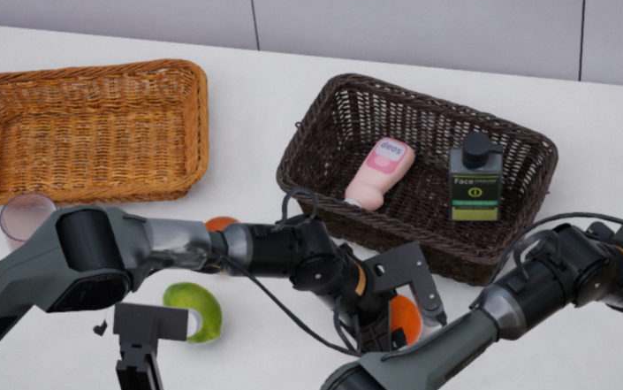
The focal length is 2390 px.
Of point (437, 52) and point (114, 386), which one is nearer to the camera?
point (114, 386)

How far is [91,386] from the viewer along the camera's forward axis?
2.744m

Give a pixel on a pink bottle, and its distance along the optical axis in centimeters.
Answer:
(365,188), 281.1 centimeters

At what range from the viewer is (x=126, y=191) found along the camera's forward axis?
110.80 inches

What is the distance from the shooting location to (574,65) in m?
2.925

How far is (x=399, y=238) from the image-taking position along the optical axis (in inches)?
108.10

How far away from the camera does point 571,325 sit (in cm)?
274.5

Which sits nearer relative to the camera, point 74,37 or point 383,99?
point 383,99

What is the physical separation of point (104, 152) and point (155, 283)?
19.4 centimetres

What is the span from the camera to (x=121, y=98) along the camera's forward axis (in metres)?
2.949

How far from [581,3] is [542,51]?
0.114 m

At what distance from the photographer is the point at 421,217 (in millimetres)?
2823

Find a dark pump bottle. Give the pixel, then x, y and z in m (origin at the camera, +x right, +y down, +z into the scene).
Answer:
(470, 172), at (0.181, -0.026, 2.727)

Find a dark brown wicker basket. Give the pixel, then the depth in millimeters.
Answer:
[390,236], 2753 millimeters

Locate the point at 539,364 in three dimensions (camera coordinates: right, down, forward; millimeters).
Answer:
(259, 193, 2718)

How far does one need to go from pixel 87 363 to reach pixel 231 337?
6.60 inches

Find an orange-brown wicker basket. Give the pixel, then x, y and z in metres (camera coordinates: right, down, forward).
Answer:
(7, 118), at (-0.374, -0.094, 2.950)

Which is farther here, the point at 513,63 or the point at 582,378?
the point at 513,63

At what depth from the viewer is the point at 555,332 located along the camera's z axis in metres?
2.741

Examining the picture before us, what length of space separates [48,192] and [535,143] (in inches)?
22.65

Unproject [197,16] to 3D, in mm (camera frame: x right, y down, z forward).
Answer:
(-143, -224, 3000)
